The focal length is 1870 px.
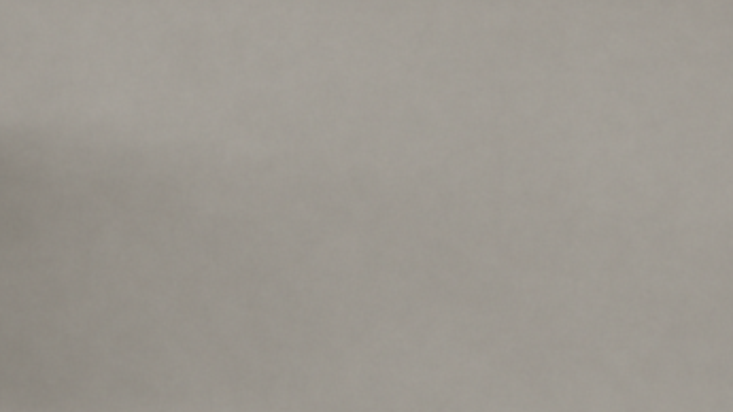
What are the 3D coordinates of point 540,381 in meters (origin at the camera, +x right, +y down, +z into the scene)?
(0.018, 0.018, 0.192)

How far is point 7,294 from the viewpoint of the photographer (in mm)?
198

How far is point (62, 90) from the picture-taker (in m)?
0.204

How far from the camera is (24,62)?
8.10 inches

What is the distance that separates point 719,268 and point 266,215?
0.048m

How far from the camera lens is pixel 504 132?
0.200 m

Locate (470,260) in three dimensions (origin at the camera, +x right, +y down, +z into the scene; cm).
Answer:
(1.1, 0.6, 19.6)

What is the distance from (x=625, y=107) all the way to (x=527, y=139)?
0.44 inches

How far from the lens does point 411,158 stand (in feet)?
0.656

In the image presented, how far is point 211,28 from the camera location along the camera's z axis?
20.6 cm

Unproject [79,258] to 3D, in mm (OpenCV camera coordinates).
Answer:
(-30, 6, 198)

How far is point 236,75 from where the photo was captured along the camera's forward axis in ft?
0.669

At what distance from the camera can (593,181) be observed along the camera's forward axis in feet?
0.651

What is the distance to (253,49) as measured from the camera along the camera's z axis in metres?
0.205

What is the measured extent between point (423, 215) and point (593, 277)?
1.9cm
